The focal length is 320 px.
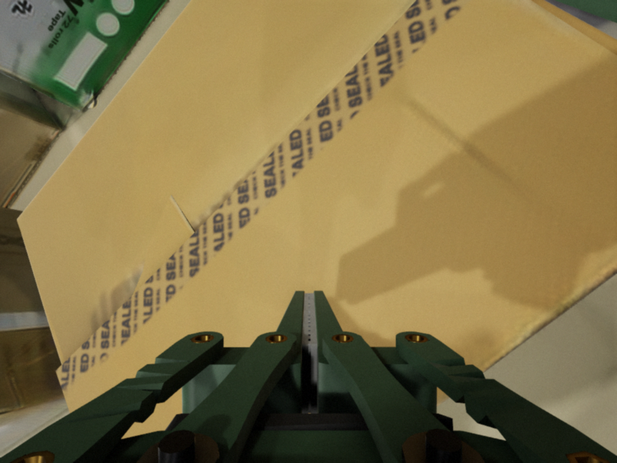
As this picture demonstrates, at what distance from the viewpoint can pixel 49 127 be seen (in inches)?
23.15

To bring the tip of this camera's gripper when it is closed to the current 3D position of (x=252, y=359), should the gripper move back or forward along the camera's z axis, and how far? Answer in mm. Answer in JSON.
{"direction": "back", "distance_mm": 88}

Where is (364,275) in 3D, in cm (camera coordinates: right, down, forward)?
(3.3, 2.5, 18.7)

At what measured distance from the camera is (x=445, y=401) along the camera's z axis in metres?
0.31

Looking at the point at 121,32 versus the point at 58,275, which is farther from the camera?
the point at 121,32

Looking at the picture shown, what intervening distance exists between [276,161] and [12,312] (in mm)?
459

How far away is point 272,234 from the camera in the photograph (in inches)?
8.42

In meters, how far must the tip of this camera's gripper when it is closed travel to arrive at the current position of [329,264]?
0.04

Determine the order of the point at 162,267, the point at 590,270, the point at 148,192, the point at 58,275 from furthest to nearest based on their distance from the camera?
the point at 58,275 → the point at 148,192 → the point at 162,267 → the point at 590,270

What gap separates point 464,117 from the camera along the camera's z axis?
18.0 cm

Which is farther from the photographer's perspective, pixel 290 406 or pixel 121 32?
pixel 121 32

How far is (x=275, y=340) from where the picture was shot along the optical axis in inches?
3.52

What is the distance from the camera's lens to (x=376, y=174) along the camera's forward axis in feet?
0.64

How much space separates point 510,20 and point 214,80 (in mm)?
204

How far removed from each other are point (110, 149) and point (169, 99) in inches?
2.99

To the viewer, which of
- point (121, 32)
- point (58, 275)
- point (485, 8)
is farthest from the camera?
point (121, 32)

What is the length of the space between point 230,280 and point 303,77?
0.491 feet

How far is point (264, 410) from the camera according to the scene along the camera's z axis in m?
0.08

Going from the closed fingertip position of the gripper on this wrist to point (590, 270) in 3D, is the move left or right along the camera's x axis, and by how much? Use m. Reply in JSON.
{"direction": "right", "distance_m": 0.129}

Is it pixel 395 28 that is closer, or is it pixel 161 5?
pixel 395 28

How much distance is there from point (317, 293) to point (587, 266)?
12.6cm

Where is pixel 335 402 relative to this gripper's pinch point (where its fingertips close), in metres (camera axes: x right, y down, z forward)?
(0.007, 0.002, -0.080)

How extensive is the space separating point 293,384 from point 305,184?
146 millimetres

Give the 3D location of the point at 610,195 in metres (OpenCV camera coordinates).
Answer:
(0.140, -0.017, 0.150)

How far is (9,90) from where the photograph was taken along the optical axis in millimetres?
586

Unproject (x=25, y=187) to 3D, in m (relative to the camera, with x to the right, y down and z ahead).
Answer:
(-0.544, -0.084, 0.621)

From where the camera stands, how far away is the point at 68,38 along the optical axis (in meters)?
0.50
